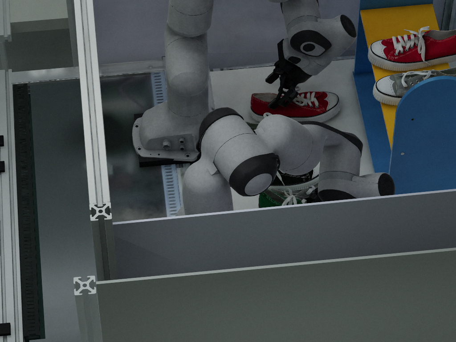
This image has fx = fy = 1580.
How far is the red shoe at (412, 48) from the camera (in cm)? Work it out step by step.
True span ≈ 10.1 cm
Edges: (410, 30), (415, 68)
Span in the image = √((415 - 410)² + (68 - 30)²) = 38 px
Depth = focal length · true span / span in the image = 1580 · 10.1 / 38 = 419.9 cm
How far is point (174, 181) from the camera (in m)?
4.248
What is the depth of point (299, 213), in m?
3.087
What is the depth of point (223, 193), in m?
3.464
